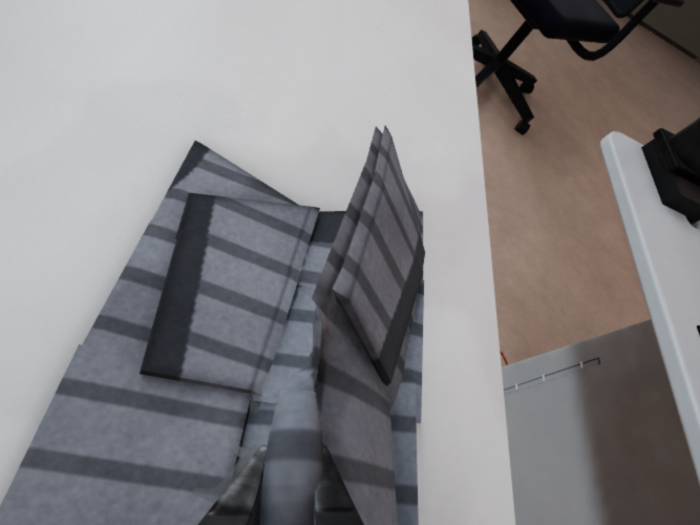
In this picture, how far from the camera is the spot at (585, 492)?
572 millimeters
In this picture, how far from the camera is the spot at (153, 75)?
259 millimeters
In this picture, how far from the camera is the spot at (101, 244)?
200 millimeters
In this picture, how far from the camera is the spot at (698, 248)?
459 millimeters
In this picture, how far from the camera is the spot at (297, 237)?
233 millimeters
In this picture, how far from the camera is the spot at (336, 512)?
80 millimeters
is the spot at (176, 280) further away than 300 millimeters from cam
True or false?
false
